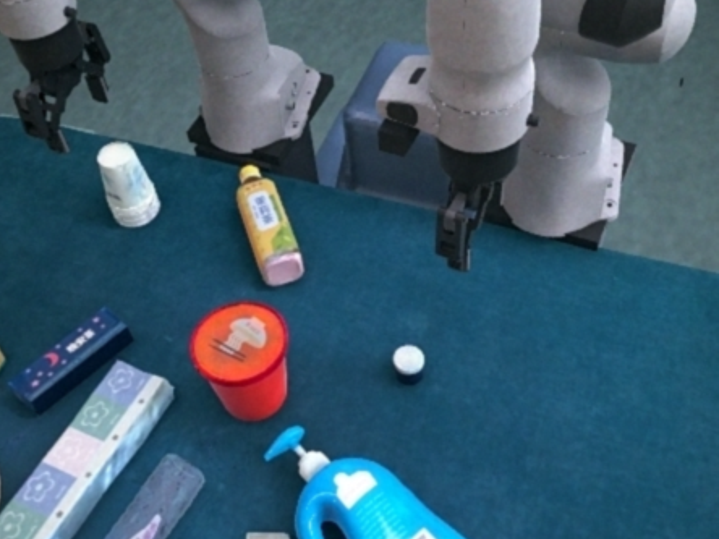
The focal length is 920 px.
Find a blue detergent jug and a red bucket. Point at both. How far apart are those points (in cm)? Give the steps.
Blue detergent jug: pixel (378, 538), depth ≈ 99.1 cm
Red bucket: pixel (248, 407), depth ≈ 114.4 cm
Gap across the image ≈ 19.2 cm
Depth gap = 114.4 − 99.1 = 15.3 cm
Distance = √(gap across the image² + depth gap²) = √(19.2² + 15.3²) = 24.6 cm
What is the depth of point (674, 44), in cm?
100.7
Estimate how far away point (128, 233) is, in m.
1.41
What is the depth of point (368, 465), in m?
1.05
